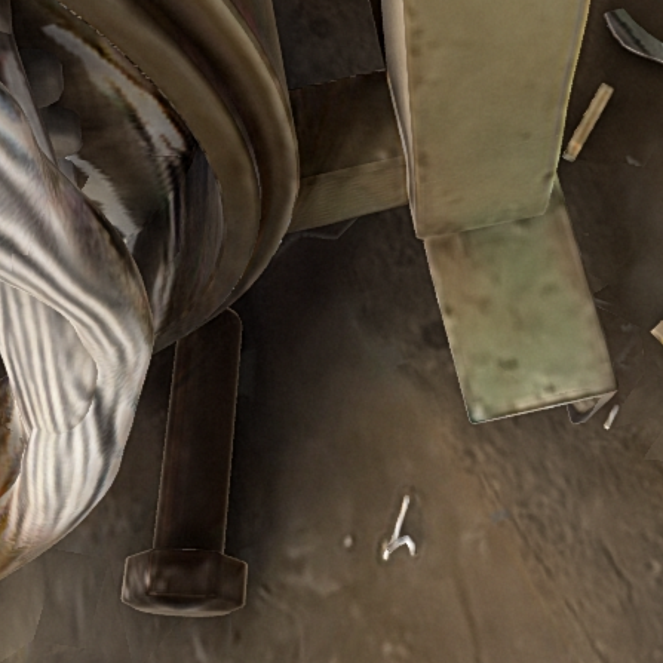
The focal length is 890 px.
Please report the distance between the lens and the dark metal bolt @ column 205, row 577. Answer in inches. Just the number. 8.1
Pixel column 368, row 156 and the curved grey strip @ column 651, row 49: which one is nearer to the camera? pixel column 368, row 156
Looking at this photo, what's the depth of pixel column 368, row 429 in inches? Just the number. 10.0
